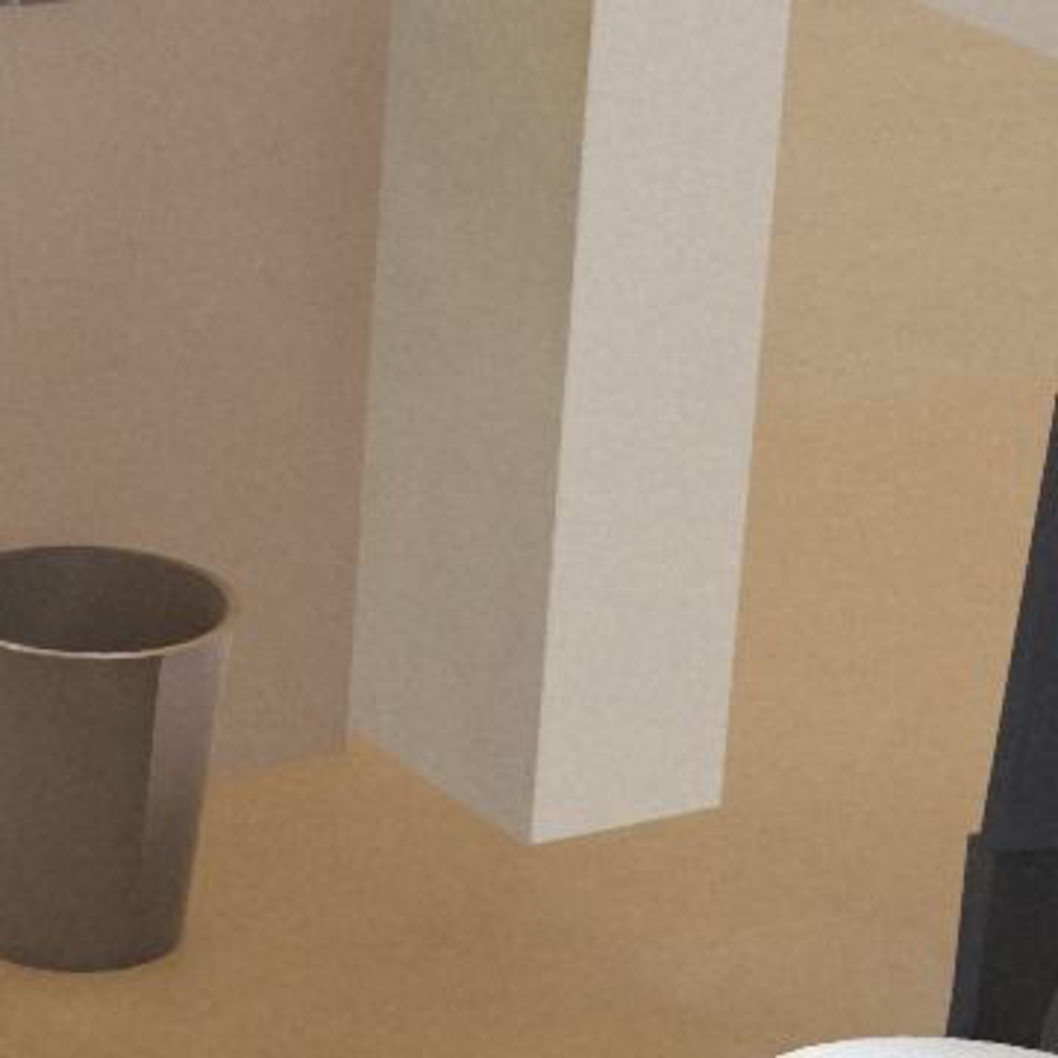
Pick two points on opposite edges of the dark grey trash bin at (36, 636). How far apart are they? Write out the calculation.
Physical size ≈ 34.9 cm
Opposite edges: (86, 546), (86, 972)
Size in pixels = 972 - 546 = 426 px
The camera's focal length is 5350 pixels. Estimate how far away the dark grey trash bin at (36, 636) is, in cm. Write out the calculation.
Depth = focal length * physical size / size in pixels = 5350 * 34.9 / 426 = 438.3 cm
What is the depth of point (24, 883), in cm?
419.1
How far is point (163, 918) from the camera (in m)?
4.231
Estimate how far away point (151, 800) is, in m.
4.167
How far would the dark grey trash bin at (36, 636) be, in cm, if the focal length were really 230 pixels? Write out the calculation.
Depth = focal length * physical size / size in pixels = 230 * 34.9 / 426 = 18.8 cm
